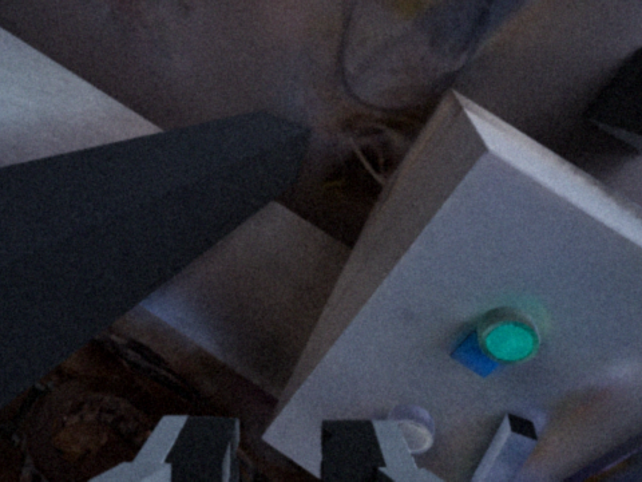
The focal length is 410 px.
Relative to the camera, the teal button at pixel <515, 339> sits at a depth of 0.211 meters.
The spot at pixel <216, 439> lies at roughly 0.071 meters from the camera.
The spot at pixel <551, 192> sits 0.194 meters from the camera.
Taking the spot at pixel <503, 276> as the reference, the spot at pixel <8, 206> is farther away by 0.134 meters.
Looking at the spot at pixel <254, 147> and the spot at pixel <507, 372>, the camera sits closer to the spot at pixel <507, 372>.
